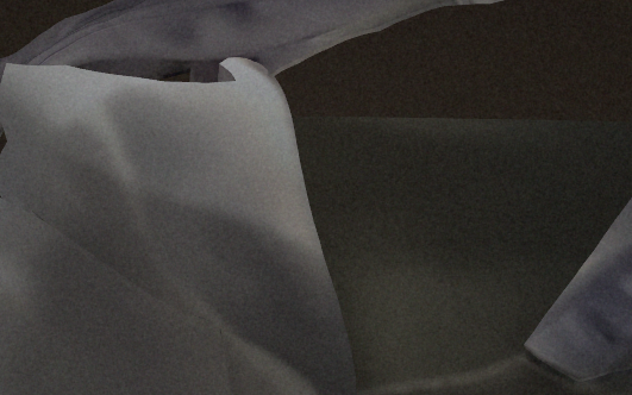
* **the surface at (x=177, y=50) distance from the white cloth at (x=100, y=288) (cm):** 10.4
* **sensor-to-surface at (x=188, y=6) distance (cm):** 25.6
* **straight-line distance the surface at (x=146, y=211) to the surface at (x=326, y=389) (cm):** 5.0
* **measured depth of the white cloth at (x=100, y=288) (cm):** 15.4
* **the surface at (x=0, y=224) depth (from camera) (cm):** 14.7
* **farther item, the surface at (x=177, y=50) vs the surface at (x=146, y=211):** surface at (x=177, y=50)
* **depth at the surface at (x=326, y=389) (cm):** 17.5
